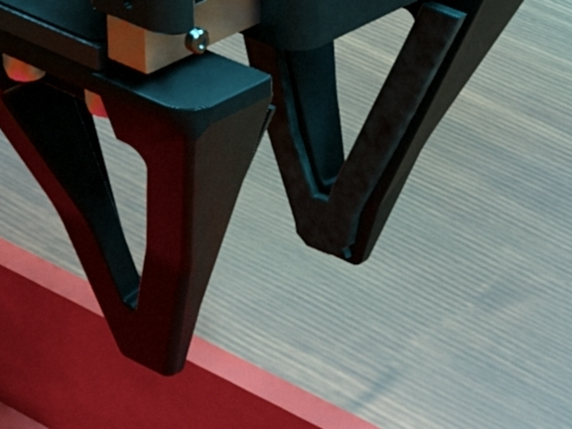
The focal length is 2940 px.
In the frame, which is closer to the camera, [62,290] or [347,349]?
[62,290]

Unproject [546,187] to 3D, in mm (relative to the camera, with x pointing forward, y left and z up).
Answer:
(730, -65, 7)

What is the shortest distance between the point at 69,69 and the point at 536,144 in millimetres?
270

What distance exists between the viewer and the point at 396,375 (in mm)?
652

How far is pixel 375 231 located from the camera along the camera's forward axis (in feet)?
1.887

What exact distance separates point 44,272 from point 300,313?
8.4 centimetres

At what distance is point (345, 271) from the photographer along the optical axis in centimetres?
69.2

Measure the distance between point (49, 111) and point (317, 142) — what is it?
68 millimetres

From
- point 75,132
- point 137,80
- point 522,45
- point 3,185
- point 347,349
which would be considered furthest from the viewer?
point 522,45

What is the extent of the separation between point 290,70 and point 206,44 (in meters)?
0.096

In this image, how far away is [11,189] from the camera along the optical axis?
0.726 metres

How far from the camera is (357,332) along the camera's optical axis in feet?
2.193

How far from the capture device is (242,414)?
0.577 meters

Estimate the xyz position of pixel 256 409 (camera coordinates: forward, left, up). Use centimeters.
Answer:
(57.3, 0.6, -3.8)

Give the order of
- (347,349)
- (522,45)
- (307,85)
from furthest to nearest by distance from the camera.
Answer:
(522,45) > (347,349) > (307,85)

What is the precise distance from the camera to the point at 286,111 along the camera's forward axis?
57.6 cm

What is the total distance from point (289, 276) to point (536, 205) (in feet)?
0.232

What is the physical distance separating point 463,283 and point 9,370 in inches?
4.70

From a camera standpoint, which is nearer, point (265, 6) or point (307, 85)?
point (265, 6)

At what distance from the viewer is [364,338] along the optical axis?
0.666 metres

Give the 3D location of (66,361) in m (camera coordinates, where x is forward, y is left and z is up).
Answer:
(0.611, 0.046, -0.031)

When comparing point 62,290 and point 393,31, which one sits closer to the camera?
point 62,290

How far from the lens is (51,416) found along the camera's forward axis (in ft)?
2.040
